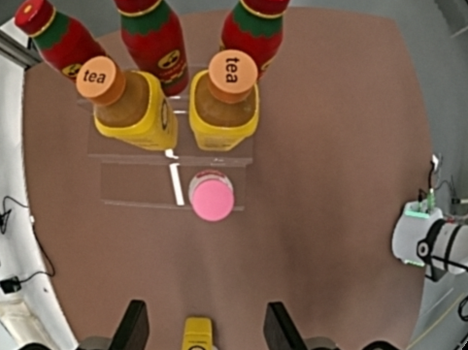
Input: Per the end effector's camera, does it need to go up or down to point at the yellow bottle located at (140, 101)?
A: up
B: down
Output: A
Input: Per the end effector's camera, does it need to go up or down to point at the spot at (141, 3)?
A: up
B: down
Output: A
Input: Does the yellow bottle located at (140, 101) appear on the left or right relative to the tool tip?
A: right
B: left
Output: B
Input: gripper has to go right for the spot at (141, 3)?
A: Yes
B: No
Output: B
Input: For the fingertips, which is closer: the spot at (249, 313) or the spot at (144, 254)?
A: the spot at (249, 313)
B: the spot at (144, 254)
Output: B
